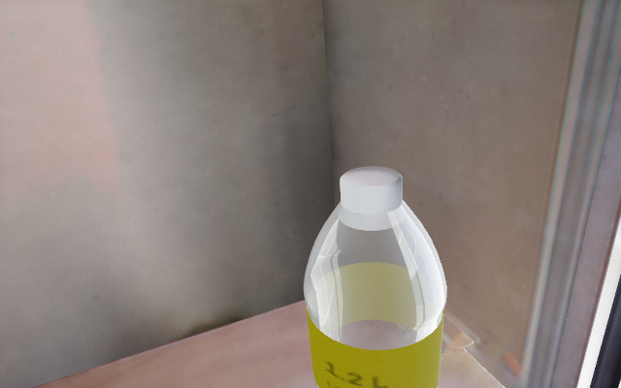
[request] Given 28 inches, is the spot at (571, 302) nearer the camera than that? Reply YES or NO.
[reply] YES.
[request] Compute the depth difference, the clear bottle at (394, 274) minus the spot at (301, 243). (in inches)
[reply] -43.4 inches.
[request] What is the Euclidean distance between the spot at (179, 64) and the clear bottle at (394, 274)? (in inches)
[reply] 36.6 inches.
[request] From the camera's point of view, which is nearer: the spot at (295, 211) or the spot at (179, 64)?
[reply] The spot at (179, 64).
